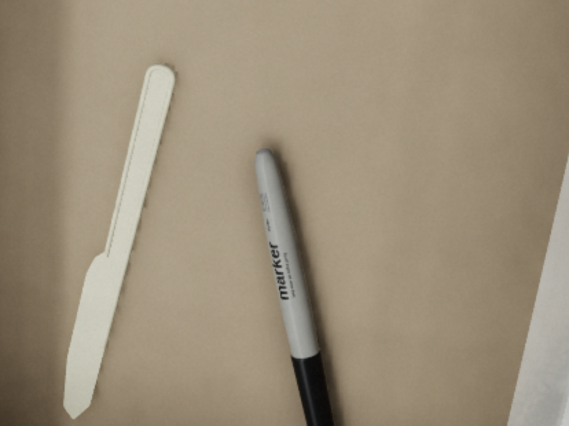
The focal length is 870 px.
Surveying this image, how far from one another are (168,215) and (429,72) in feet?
0.38

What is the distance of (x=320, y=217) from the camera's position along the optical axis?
0.34 m

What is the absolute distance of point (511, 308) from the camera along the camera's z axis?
34.7cm

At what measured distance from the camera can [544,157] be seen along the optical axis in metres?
0.33

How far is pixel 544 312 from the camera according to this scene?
19.2 cm

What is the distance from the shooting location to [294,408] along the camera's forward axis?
36.9 cm

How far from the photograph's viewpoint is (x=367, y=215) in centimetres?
34.0

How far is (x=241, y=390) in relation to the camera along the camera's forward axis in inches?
14.52

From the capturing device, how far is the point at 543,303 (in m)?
0.19

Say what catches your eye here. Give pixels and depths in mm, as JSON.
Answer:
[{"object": "cream knife", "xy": [125, 212], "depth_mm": 346}]

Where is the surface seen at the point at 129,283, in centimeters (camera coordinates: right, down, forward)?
(-6.5, 3.0, 35.8)

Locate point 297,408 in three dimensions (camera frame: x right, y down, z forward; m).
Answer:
(0.005, 0.084, 0.369)
